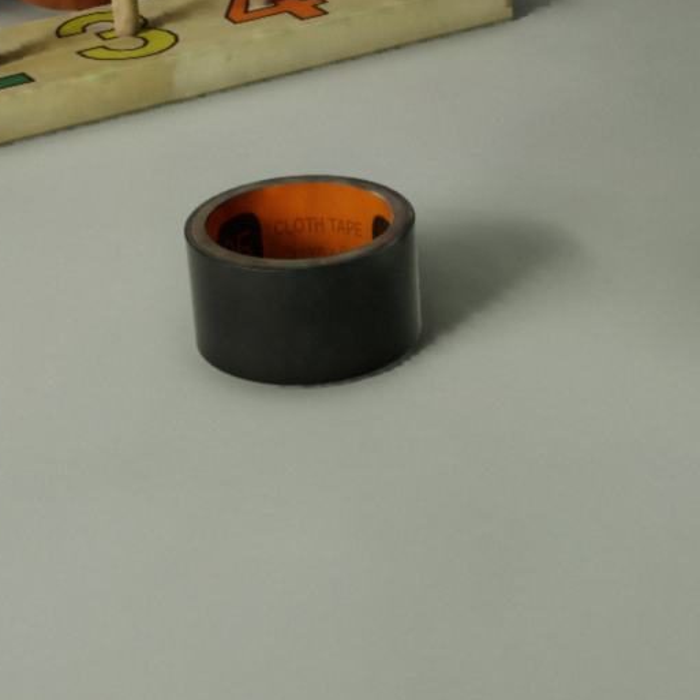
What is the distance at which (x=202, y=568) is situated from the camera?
0.352 meters

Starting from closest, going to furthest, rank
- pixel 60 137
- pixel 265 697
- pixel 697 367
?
pixel 265 697 → pixel 697 367 → pixel 60 137

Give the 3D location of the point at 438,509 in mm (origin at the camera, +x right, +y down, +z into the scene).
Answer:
(15, 28, 364)

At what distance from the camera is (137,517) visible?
0.368 metres

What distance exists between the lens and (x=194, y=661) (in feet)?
1.079

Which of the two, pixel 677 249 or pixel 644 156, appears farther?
pixel 644 156

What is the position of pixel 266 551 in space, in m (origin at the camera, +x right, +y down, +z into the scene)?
(-0.014, 0.034, 0.355)

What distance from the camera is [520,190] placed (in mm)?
485

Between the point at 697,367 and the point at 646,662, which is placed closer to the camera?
the point at 646,662

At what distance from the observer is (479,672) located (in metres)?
0.322

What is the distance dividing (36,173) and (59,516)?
161 millimetres

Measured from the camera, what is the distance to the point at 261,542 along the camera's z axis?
35.8 cm

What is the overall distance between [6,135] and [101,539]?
19.2cm

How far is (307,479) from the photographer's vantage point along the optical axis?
1.233ft

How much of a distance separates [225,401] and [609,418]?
7.3 centimetres

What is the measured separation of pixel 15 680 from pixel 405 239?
124mm

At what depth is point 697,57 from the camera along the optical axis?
1.824 feet

